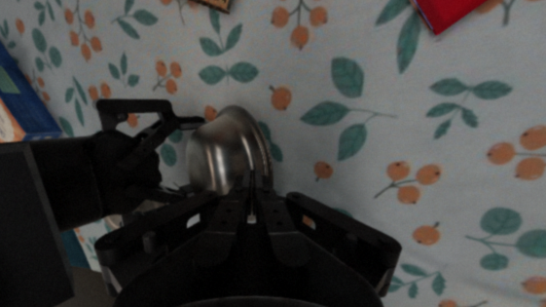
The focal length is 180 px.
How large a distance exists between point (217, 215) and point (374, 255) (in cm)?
6.8

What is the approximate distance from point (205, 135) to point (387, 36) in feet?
0.624

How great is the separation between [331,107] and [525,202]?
0.199 metres

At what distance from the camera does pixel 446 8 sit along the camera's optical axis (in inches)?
6.58

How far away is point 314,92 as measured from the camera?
0.209m

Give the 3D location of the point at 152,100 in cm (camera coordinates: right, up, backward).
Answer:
(-11.6, 4.9, -16.6)

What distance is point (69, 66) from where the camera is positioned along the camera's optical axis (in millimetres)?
273

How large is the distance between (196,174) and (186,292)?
145mm

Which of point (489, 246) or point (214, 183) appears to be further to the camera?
point (489, 246)

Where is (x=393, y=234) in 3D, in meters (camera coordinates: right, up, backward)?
(0.139, -0.097, -0.229)

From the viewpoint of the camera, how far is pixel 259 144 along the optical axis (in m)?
0.168

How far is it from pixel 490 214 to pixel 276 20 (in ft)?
0.959

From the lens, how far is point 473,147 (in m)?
0.193

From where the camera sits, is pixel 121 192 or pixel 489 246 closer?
pixel 121 192

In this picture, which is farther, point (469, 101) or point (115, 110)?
point (469, 101)

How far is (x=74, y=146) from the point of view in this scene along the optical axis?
12.6cm

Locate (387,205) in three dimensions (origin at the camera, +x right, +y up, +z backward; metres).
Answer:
(0.127, -0.060, -0.222)

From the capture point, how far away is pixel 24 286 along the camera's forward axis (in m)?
0.080

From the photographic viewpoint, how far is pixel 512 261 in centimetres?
21.1

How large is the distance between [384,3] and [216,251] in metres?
0.235

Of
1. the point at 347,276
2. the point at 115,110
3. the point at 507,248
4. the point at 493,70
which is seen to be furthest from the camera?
the point at 507,248

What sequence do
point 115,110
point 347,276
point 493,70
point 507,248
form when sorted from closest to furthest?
point 347,276 → point 115,110 → point 493,70 → point 507,248

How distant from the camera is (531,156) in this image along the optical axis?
0.186 meters
